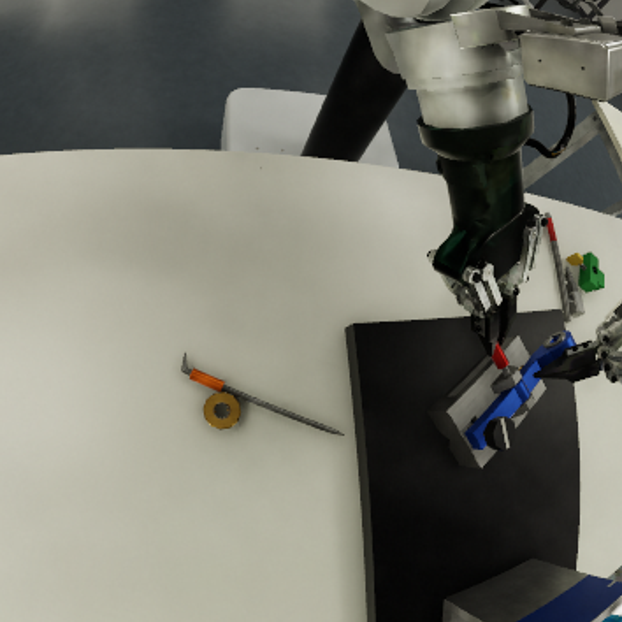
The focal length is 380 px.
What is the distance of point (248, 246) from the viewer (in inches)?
12.82

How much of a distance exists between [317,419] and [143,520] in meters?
0.164

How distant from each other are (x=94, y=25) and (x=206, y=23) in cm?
51.2

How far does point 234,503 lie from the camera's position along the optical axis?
0.272 metres

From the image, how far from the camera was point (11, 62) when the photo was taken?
0.989m

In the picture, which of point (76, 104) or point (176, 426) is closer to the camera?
point (176, 426)

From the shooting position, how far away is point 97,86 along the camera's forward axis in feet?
3.525

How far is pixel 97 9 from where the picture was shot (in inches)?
45.63

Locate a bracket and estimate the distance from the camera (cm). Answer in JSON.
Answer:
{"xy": [538, 615], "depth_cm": 20.2}

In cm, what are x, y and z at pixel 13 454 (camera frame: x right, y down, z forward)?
(-23.5, 12.1, 22.7)

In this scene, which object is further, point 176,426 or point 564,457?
point 564,457

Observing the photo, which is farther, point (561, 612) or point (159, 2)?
point (159, 2)

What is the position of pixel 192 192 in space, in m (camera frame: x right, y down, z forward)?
(-0.107, -0.107, 0.323)

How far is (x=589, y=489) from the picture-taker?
378 millimetres

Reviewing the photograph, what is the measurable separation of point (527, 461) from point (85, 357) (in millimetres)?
423

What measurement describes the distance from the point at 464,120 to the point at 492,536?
1.174 feet

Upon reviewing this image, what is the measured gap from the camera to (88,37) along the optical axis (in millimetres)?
1113

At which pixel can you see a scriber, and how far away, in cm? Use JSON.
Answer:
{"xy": [215, 382], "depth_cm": 28.2}

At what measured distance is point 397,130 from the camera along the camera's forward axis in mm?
1388

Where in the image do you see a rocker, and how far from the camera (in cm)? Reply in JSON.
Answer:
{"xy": [498, 429], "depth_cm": 24.9}
